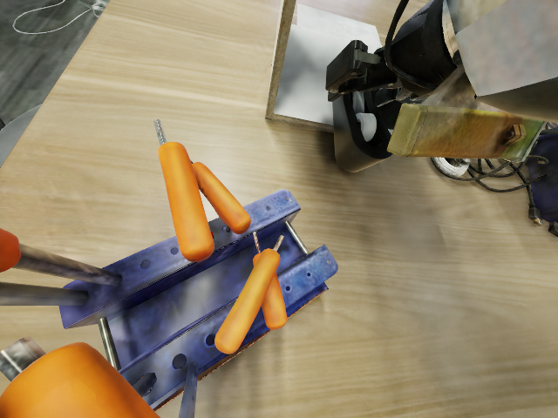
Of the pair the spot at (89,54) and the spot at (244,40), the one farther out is the spot at (244,40).
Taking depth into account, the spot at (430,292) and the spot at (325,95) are 36.0 centimeters apart.
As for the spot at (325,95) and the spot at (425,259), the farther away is the spot at (325,95).
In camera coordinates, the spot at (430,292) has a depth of 28.3 centimeters.
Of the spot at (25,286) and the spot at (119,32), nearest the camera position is the spot at (25,286).
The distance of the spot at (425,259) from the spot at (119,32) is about 63.7 centimeters.
